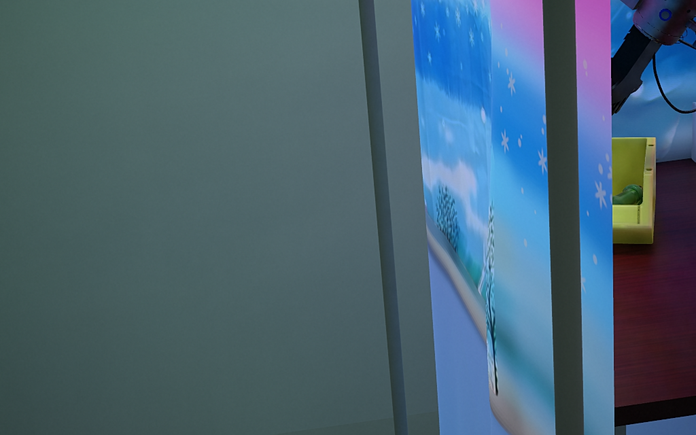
Operator: what is distance of point [618, 198] to the camera
(in meters) A rough figure will do.
Robot: 1.5 metres
Operator: Distance of point [671, 22] from the lens, in meters? A rough figure will do.
Robot: 1.3 metres
Operator: distance from camera to point [644, 205], in meters? A rough figure will do.
Robot: 1.4 metres
Operator: What depth does the camera see point [627, 172] at, in meters? A rough figure will do.
Robot: 1.5 metres
Operator: What is the true 3D distance from point [671, 22] to point [640, 71], in meters? A rough figure will do.
Robot: 0.1 metres
